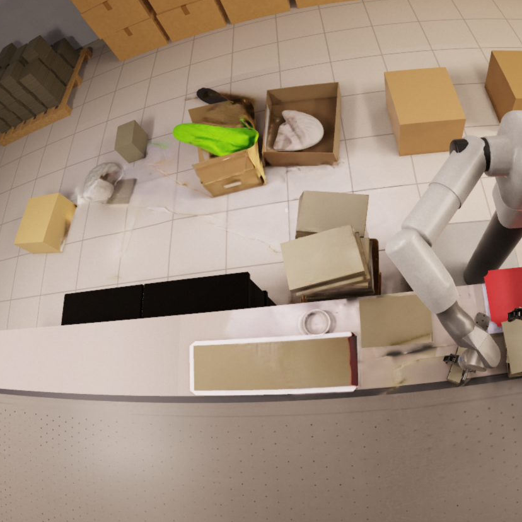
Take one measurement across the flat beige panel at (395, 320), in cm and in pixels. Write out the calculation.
Physical size ~ 22.9 cm
Edges: (360, 323), (431, 317)
Size in the image = sqrt((431 - 360)**2 + (323 - 317)**2) = 71 px
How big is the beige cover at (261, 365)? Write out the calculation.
Physical size ~ 57.1 cm
Edges: (189, 369), (357, 361)
Size in the image = sqrt((357 - 189)**2 + (369 - 361)**2) = 168 px
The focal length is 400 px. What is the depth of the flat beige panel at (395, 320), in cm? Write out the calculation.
Distance from the camera = focal length * physical size / size in the image = 400 * 22.9 / 71 = 129.0 cm
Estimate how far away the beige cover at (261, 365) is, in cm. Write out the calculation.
Distance from the camera = focal length * physical size / size in the image = 400 * 57.1 / 168 = 136.0 cm
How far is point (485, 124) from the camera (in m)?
2.15
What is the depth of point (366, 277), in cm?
116.4
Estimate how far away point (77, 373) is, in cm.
149.7
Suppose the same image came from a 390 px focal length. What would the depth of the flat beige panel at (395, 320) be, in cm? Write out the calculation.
Distance from the camera = focal length * physical size / size in the image = 390 * 22.9 / 71 = 125.8 cm
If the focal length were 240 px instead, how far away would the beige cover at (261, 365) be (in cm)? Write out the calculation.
Distance from the camera = focal length * physical size / size in the image = 240 * 57.1 / 168 = 81.6 cm
